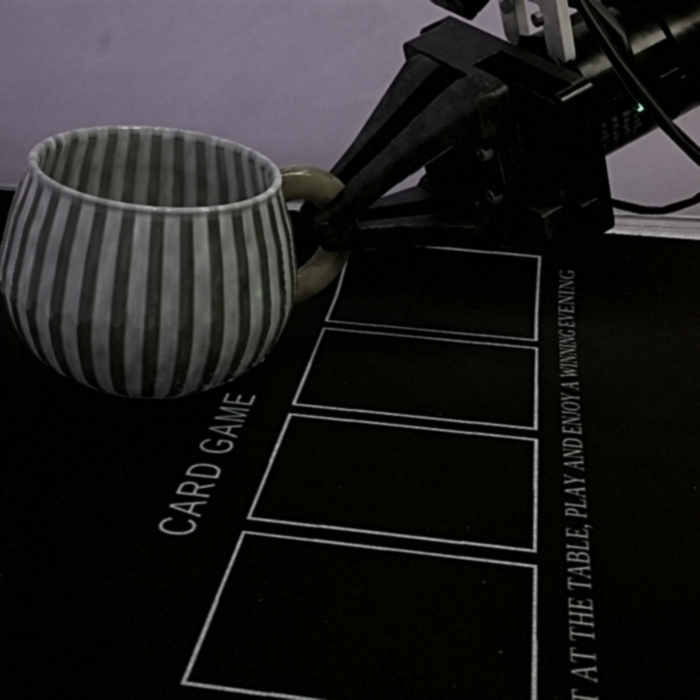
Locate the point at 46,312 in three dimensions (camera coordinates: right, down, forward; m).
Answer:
(-0.099, -0.012, 0.366)

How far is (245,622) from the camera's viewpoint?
0.330m

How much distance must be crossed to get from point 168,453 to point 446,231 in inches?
5.30

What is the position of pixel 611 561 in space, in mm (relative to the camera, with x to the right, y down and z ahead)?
(83, 68, 361)

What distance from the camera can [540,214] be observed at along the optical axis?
1.384 ft

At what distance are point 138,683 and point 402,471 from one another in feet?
0.433

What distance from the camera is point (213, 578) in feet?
1.140

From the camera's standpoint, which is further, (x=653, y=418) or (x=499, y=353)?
(x=499, y=353)

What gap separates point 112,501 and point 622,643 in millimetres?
172

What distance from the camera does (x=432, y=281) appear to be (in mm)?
547

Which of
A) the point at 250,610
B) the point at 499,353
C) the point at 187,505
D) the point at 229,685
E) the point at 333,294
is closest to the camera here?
the point at 229,685

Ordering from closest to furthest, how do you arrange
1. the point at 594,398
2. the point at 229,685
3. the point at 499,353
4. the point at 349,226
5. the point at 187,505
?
1. the point at 229,685
2. the point at 187,505
3. the point at 349,226
4. the point at 594,398
5. the point at 499,353

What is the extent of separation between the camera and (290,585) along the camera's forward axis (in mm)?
345

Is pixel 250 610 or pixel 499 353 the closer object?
pixel 250 610

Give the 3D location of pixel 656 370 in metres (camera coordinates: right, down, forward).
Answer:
(0.130, 0.009, 0.480)

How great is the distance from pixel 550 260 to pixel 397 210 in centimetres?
13.3

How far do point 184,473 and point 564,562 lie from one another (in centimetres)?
13.5

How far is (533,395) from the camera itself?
457mm

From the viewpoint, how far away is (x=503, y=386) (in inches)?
18.21

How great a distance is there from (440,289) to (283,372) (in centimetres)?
11.0

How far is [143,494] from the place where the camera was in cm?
38.6

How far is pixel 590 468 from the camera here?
409 mm

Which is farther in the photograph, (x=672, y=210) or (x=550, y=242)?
(x=672, y=210)
